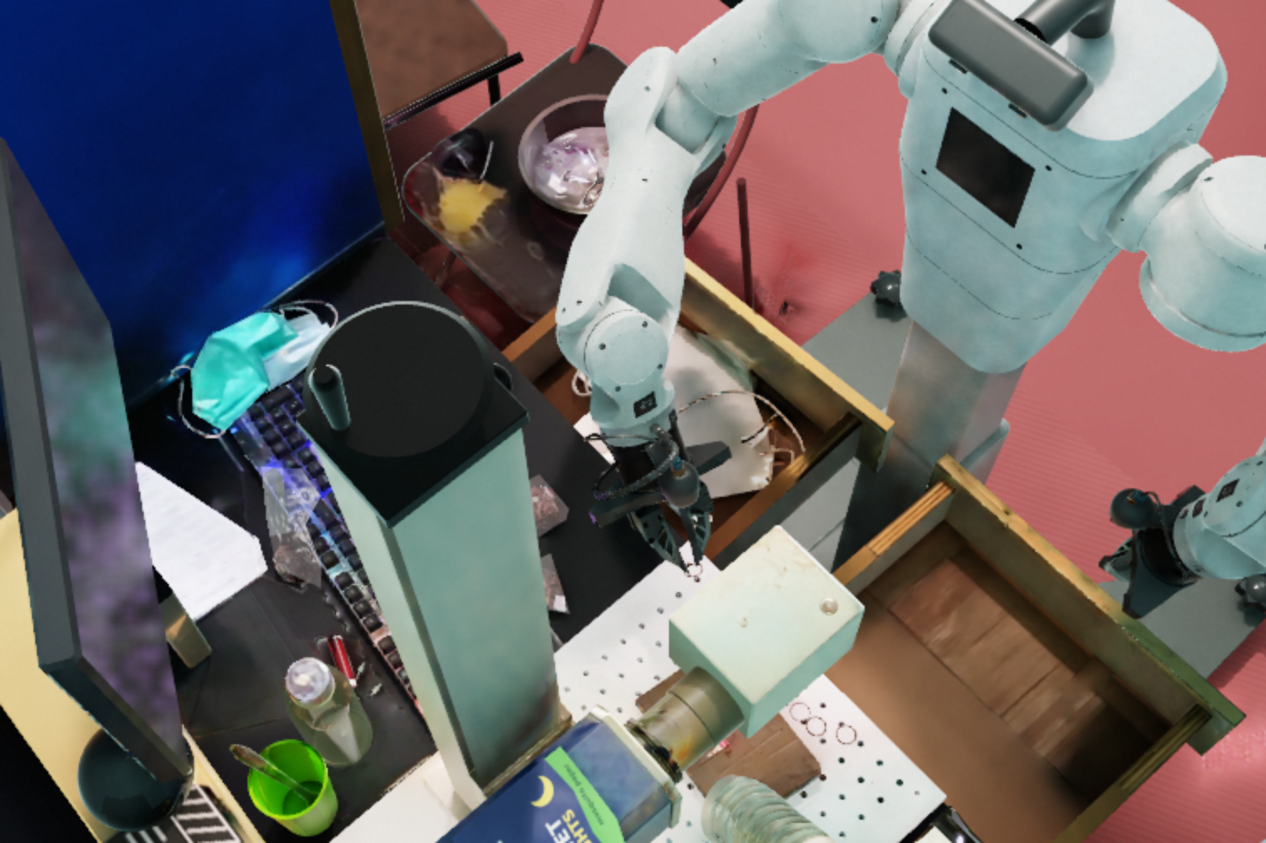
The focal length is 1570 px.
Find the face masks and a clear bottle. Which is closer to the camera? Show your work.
Face masks: pixel (243, 377), depth ≈ 173.4 cm
Clear bottle: pixel (353, 733), depth ≈ 149.8 cm
Comparison: 149.8 < 173.4
Closer: clear bottle
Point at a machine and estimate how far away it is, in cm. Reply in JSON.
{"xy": [452, 581], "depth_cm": 93.3}
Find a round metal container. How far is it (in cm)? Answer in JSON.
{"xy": [571, 114], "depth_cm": 230.2}
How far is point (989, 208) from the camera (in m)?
1.34
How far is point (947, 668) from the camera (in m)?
1.73
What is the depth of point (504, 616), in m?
1.04
